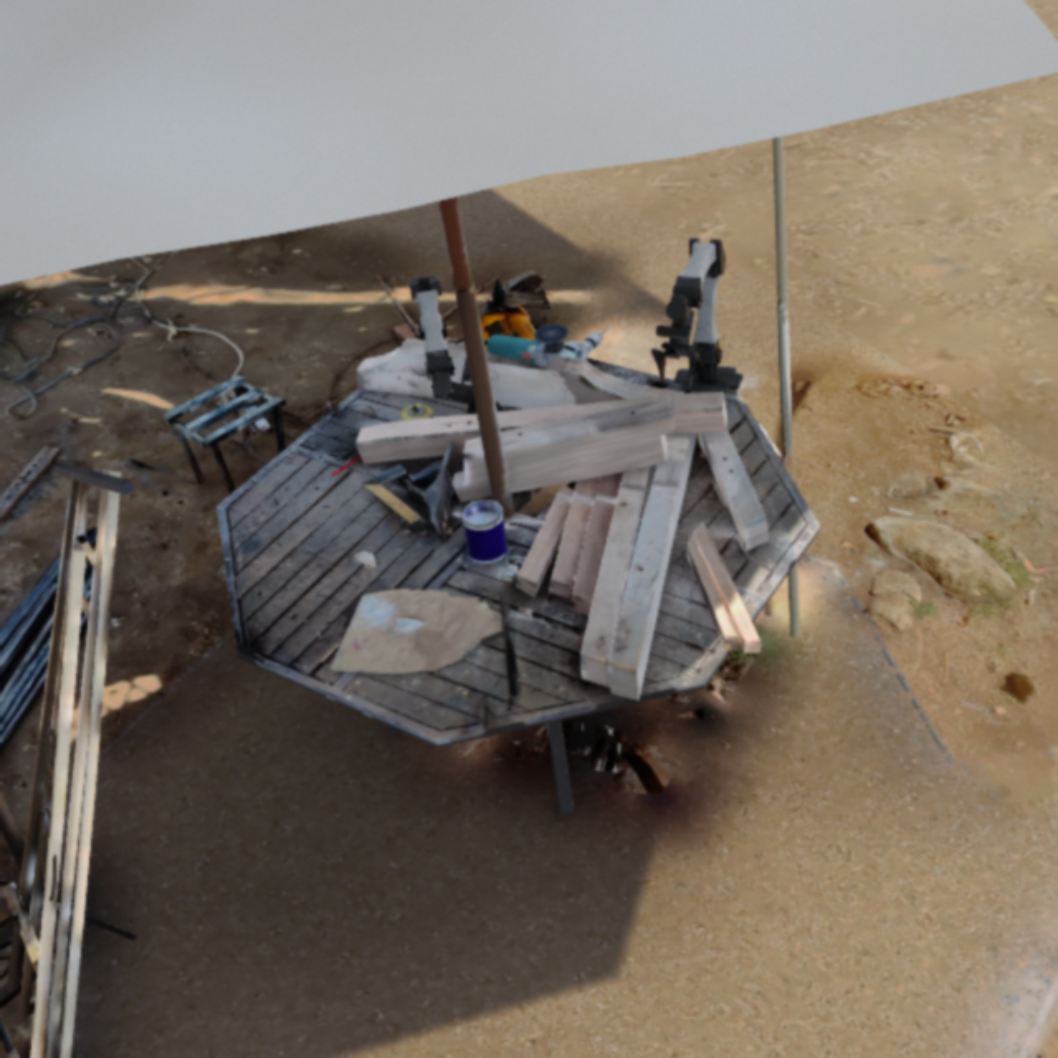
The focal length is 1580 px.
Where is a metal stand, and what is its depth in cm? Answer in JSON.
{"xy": [192, 430], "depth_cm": 556.5}
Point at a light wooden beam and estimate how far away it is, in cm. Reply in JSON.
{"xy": [428, 438], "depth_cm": 449.0}
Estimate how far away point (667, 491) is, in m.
4.157
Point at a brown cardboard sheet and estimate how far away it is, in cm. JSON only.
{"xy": [424, 629], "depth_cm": 398.2}
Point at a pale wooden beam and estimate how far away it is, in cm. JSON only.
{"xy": [662, 519], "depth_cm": 406.4}
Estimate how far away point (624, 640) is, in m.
3.728
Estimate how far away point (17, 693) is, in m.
5.005
